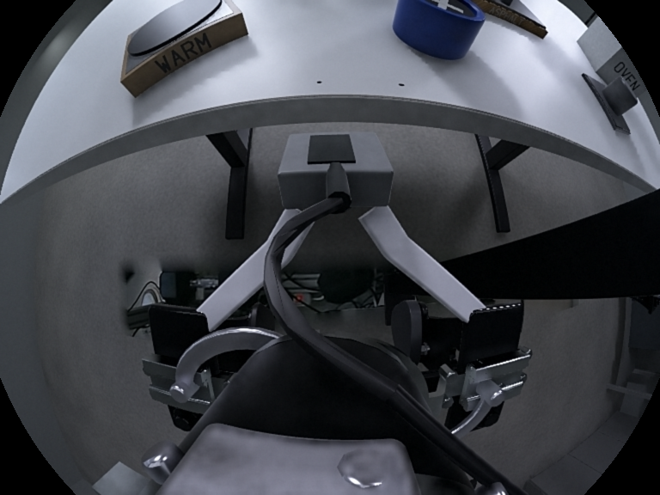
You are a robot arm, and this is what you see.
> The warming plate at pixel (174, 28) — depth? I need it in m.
0.101 m
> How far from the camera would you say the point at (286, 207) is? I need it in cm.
6.4 cm
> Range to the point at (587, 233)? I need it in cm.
10.5 cm
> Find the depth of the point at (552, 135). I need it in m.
0.120 m
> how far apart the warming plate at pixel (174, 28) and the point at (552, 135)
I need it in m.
0.297 m
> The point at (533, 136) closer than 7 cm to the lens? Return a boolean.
false
